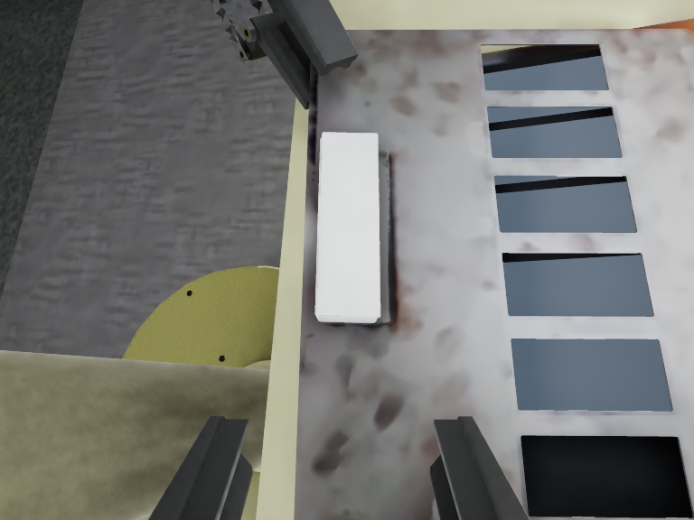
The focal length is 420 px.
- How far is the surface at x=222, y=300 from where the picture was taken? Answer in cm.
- 85.8 centimeters
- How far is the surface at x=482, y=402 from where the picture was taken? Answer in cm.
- 20.5 centimeters
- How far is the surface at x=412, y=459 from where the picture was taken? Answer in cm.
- 19.8 centimeters
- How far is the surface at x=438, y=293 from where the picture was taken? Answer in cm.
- 22.1 centimeters
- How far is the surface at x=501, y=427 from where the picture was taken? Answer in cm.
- 20.2 centimeters
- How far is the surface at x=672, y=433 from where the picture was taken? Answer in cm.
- 20.0 centimeters
